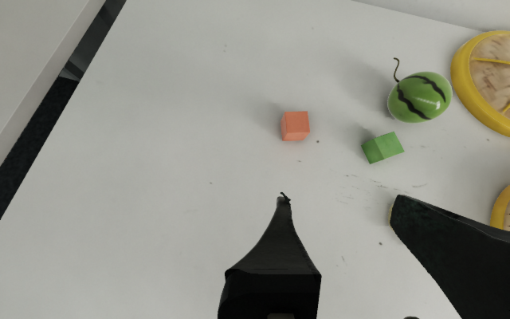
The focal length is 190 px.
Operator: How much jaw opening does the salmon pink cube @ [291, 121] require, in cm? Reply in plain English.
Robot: The salmon pink cube @ [291, 121] has a width of 4.2 cm.
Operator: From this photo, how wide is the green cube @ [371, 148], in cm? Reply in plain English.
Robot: The physical width of the green cube @ [371, 148] comes out to 3.4 cm.
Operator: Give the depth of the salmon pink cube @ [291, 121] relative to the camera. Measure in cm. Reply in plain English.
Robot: Looking through the camera, the salmon pink cube @ [291, 121] is about 28.1 cm away.
